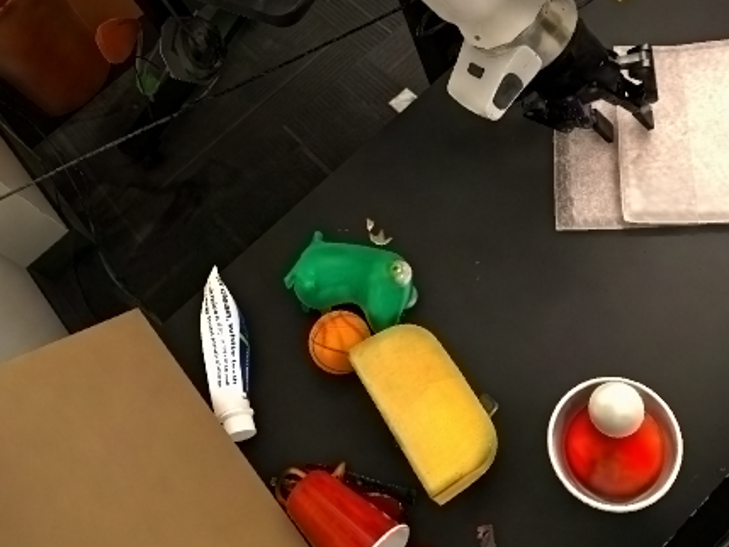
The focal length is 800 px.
the yellow sponge width (real): 3.1in
the green frog toy at (313, 274) depth value: 30.7in
the yellow sponge longest visible dimension: 5.9in
